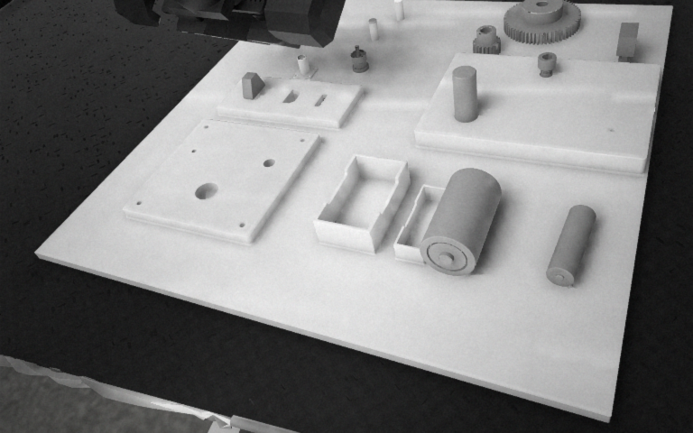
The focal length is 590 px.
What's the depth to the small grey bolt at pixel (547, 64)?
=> 16.8 in
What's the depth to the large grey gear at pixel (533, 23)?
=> 19.5 in
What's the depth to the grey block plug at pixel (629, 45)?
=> 17.1 in
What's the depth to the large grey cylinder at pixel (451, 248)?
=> 12.8 in
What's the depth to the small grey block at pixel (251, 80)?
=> 19.3 in
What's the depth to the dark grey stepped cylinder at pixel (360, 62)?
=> 19.9 in
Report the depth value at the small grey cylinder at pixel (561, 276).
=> 12.5 in
